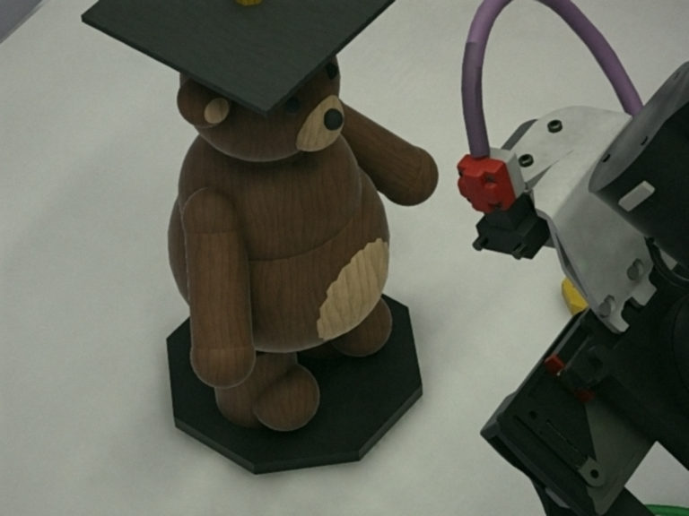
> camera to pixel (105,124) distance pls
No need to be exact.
1.4 metres
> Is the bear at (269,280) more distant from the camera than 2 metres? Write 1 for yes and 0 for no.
0
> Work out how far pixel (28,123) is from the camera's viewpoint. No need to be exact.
1.5 metres
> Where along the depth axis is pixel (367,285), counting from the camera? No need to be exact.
1.2 metres
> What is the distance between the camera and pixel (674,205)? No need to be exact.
0.8 metres
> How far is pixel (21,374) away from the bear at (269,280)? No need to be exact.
0.2 metres
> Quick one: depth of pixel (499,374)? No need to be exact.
1.3 metres
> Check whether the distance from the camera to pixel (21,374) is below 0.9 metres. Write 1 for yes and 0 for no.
0
